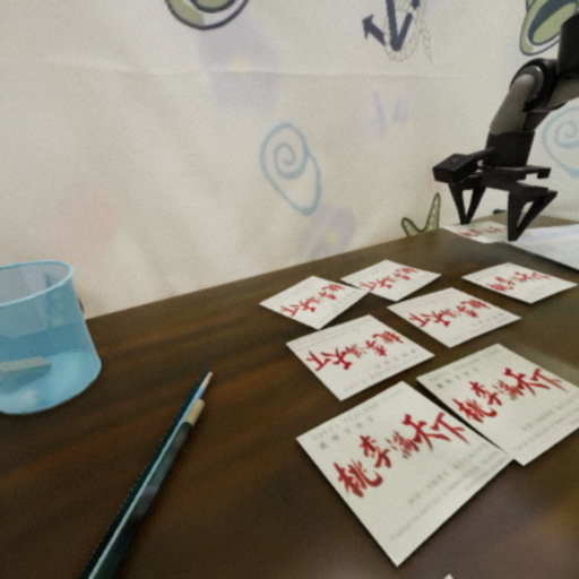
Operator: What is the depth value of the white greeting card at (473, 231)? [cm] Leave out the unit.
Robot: 54.7
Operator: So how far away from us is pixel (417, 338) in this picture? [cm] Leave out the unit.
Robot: 34.4
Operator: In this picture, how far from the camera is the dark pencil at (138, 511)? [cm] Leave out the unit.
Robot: 19.0
